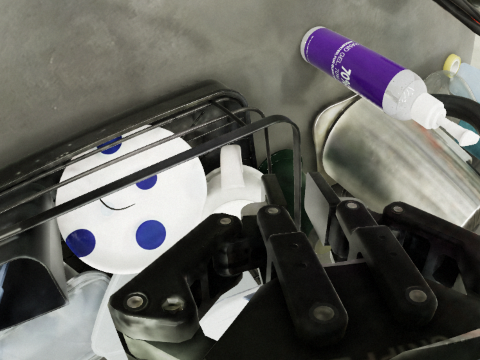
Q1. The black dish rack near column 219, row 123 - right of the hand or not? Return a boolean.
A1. false

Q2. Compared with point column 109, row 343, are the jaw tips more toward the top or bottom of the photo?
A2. The jaw tips are closer to the top edge than point column 109, row 343.

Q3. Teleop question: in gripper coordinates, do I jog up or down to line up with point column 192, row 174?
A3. It's down.

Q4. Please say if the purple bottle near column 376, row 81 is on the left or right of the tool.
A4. right

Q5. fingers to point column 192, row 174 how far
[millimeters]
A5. Looks like 131 mm.

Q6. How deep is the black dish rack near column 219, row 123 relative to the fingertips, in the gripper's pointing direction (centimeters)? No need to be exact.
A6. Close to 20 cm.

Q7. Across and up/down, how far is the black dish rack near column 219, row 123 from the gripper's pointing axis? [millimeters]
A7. Shift 36 mm left and 16 mm down.

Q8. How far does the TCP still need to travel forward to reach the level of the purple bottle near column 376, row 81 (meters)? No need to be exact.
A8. Close to 0.12 m.

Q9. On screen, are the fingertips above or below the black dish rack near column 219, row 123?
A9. In the picture, the fingertips are below the black dish rack near column 219, row 123.

